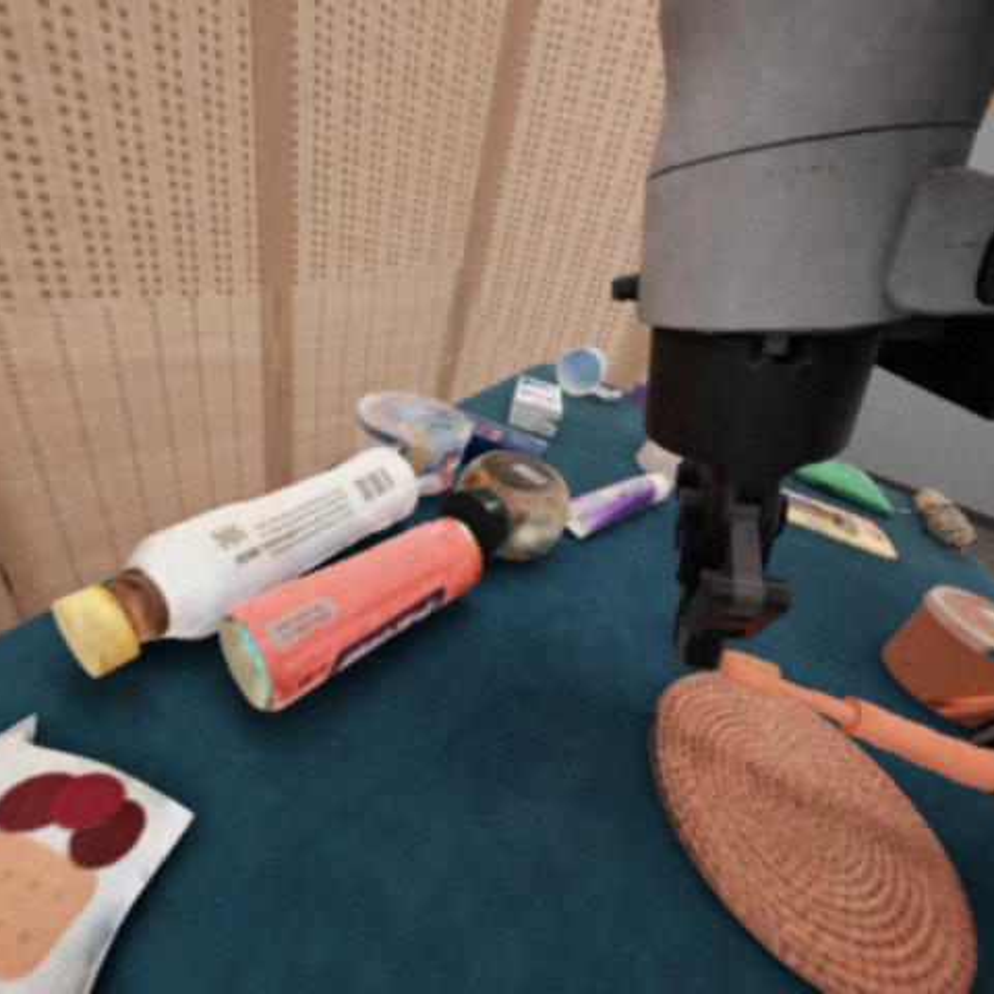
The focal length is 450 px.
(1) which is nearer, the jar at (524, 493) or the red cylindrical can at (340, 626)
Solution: The red cylindrical can
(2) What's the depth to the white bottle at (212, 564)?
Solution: Approx. 9.0 in
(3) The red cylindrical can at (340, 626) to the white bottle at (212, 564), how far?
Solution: Approx. 2.8 in
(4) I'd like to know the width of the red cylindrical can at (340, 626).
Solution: Approx. 2.0 in
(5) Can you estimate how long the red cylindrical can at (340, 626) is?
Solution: Approx. 6.0 in
